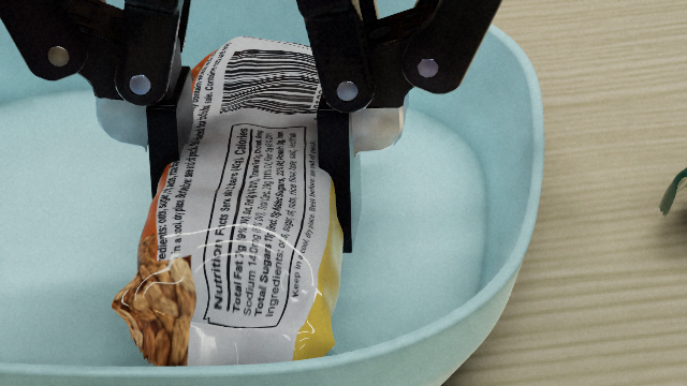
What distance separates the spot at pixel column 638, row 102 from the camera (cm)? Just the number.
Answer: 63.5
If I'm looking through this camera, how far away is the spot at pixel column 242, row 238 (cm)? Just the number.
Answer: 50.0
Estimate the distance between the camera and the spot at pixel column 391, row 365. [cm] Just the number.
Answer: 49.0
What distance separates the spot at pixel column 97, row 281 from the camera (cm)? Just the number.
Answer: 56.0
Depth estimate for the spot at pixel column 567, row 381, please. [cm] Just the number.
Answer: 52.7
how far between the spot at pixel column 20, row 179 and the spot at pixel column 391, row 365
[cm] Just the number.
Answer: 15.3
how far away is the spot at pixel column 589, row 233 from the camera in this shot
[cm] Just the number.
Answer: 57.9
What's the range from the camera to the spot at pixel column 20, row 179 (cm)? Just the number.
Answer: 60.4
